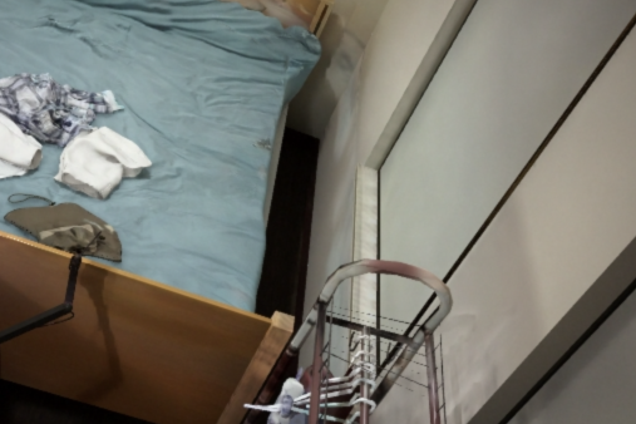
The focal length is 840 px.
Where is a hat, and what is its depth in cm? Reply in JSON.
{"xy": [78, 230], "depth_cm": 261.8}
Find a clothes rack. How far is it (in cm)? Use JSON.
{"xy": [314, 400], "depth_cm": 169.6}
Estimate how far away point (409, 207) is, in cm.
305.8
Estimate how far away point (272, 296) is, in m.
3.948
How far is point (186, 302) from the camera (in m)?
2.485
